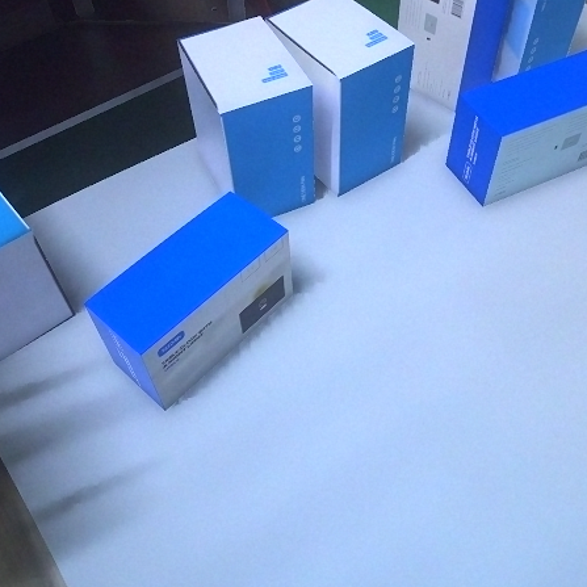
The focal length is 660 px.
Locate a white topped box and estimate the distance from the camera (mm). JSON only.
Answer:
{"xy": [260, 160], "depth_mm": 620}

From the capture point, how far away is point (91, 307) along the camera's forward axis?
51.5 cm

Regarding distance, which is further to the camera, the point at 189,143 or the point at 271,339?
the point at 189,143

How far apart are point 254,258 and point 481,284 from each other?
23.3cm

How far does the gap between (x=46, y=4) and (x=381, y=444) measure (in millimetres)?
639

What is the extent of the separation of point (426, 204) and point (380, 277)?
0.110m

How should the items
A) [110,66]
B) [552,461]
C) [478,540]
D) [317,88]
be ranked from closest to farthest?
[478,540], [552,461], [317,88], [110,66]

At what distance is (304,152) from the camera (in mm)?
636

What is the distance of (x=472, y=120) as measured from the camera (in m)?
0.644

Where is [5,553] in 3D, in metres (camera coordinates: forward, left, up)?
(0.509, 0.220, -0.199)

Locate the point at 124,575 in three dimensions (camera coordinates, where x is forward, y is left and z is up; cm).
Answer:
(49.1, 12.5, -20.8)

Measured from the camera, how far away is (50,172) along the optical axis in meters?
0.885

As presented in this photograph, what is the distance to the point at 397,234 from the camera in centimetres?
67.0

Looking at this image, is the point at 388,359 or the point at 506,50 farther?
the point at 506,50

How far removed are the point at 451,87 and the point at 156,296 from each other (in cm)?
44.6

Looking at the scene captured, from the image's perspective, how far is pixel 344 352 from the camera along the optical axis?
59.3cm

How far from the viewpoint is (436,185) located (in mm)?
707

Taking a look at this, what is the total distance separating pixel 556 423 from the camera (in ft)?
1.792

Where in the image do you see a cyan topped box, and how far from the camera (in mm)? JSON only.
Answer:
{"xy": [4, 282], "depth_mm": 545}
